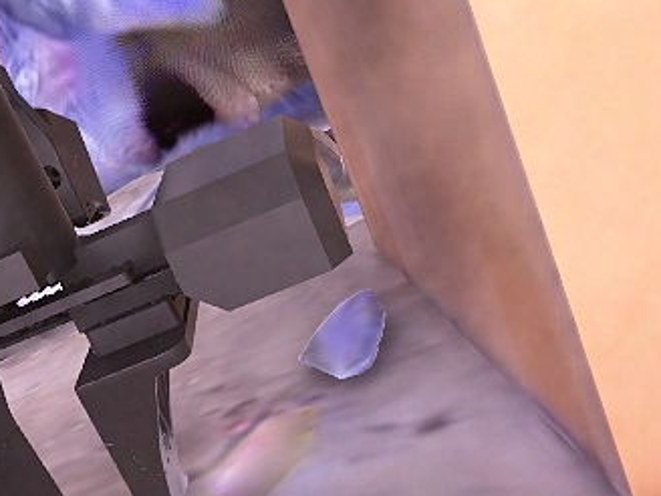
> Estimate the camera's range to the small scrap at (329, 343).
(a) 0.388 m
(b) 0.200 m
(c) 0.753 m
(a)
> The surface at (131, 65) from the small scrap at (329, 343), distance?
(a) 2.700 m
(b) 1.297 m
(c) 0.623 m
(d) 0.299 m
(d)
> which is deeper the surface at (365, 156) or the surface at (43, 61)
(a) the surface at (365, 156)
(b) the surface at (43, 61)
(b)
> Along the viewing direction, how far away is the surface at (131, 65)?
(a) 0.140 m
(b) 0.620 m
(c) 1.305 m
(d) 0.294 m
(b)
